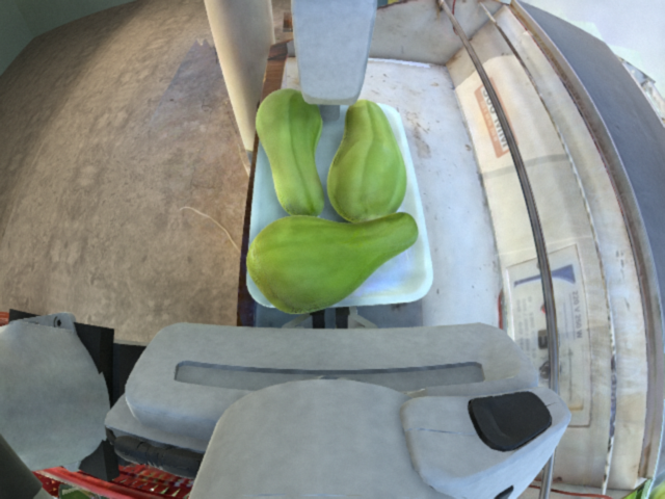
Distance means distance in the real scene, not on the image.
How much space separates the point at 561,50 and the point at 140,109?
197.4 centimetres

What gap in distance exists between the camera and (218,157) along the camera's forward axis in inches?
54.10

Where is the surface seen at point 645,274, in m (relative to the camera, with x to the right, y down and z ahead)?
(0.227, 0.018, 0.132)

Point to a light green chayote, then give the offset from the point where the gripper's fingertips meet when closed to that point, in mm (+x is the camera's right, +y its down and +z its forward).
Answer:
(283, 146), offset (-36, -126, 5)

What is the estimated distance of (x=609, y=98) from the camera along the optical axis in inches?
6.94

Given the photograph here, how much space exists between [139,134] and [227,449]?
1.827m

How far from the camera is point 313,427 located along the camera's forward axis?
2.53 inches

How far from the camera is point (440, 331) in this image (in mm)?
153

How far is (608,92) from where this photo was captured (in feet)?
0.592

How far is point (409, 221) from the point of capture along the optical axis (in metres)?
0.204

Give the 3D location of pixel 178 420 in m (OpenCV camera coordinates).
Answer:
(-0.060, 0.067, 0.093)

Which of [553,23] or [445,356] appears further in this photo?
[553,23]

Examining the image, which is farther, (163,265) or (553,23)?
(163,265)

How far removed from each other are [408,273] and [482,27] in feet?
1.212

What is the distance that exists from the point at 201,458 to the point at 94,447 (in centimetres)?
25.1

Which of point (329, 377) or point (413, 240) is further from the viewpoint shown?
point (413, 240)

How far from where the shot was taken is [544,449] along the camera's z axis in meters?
0.065

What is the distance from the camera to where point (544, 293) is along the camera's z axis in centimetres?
15.3
